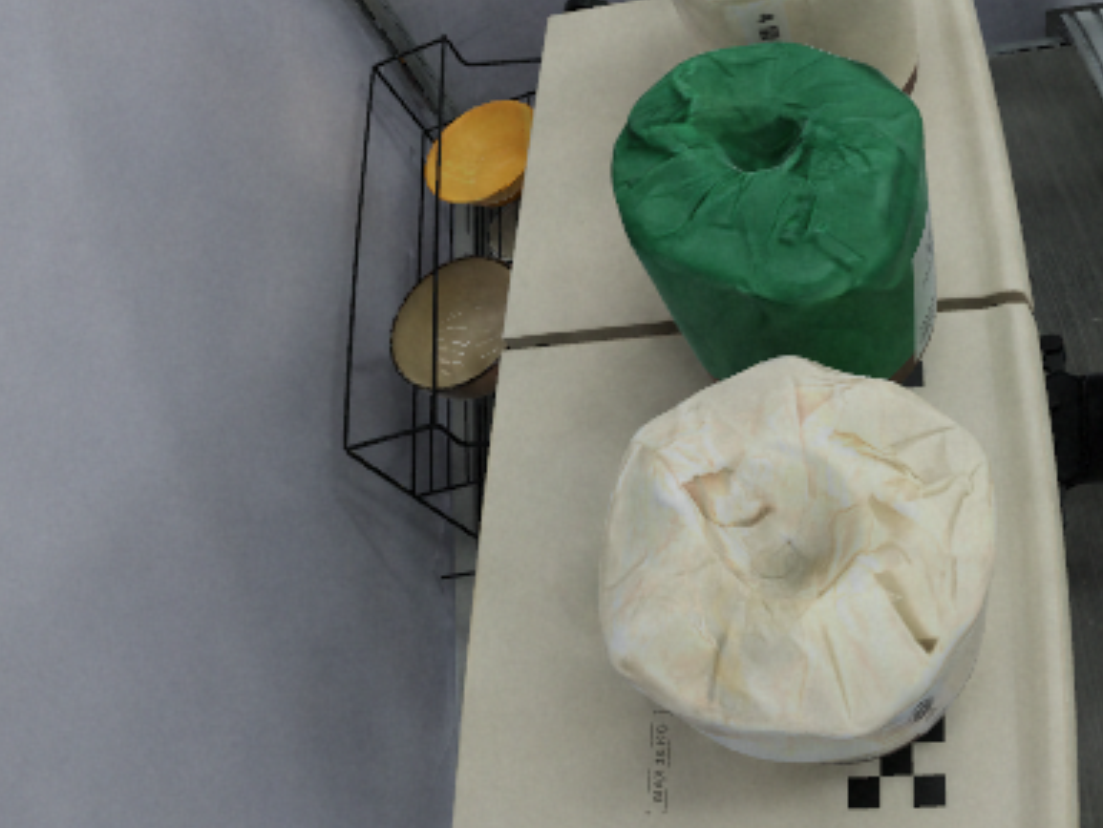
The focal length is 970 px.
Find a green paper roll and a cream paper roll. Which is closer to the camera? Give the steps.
Green paper roll: at (737, 230), depth ≈ 31.3 cm
Cream paper roll: at (820, 574), depth ≈ 27.4 cm
Depths: 27.4 < 31.3
Closer to the camera: cream paper roll
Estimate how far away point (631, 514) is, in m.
0.28
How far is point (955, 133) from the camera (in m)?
0.44
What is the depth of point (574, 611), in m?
0.41
